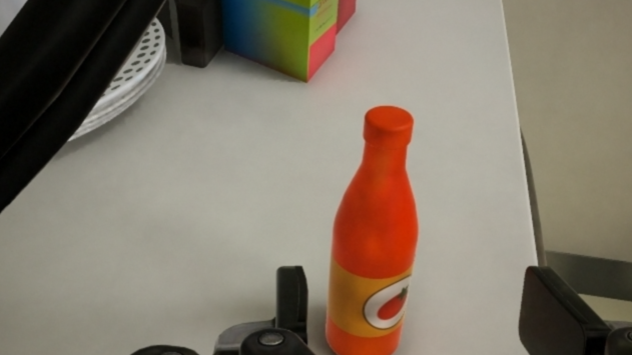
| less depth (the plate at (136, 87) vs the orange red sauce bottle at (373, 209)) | The orange red sauce bottle |
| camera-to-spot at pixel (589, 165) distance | 51 in |
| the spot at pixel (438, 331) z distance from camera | 11 in |
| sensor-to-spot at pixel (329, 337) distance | 10 in |
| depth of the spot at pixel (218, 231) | 13 in |
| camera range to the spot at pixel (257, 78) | 19 in |
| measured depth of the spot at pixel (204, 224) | 13 in |
